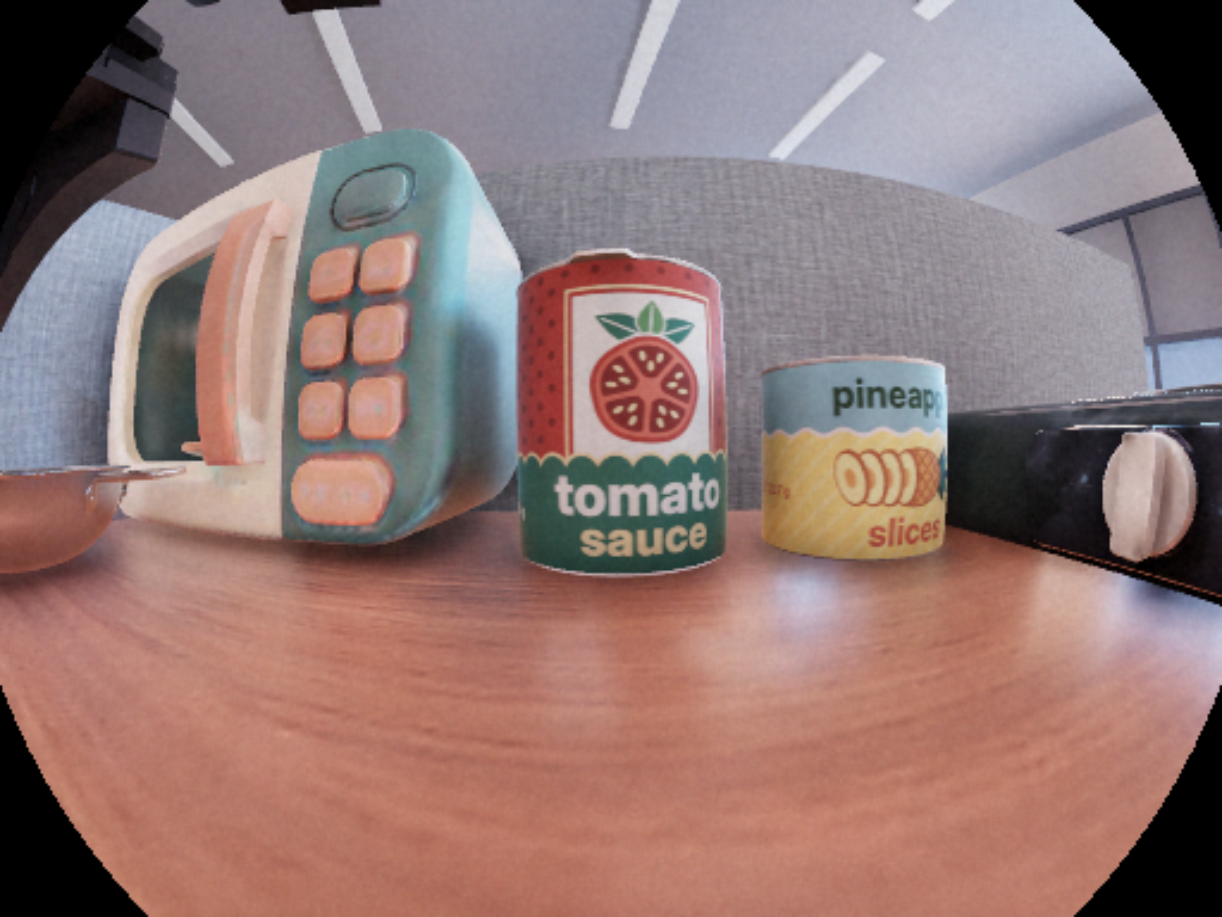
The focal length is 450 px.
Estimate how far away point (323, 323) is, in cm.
11.7
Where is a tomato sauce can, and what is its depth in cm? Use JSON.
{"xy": [631, 476], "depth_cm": 10.8}
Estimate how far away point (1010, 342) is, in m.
0.203
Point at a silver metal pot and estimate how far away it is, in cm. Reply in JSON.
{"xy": [106, 490], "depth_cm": 7.5}
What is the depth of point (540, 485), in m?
0.116
